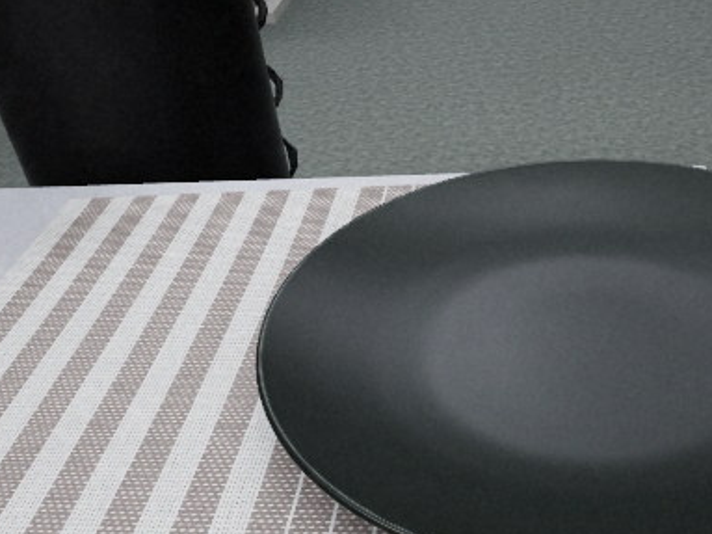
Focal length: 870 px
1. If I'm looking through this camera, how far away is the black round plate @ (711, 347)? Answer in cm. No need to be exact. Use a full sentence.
In this image, the depth of the black round plate @ (711, 347) is roughly 27 centimeters.
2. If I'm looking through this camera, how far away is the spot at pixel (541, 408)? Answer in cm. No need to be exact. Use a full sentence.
In this image, the depth of the spot at pixel (541, 408) is roughly 25 centimeters.
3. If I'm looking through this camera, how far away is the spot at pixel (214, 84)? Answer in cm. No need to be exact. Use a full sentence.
In this image, the depth of the spot at pixel (214, 84) is roughly 49 centimeters.
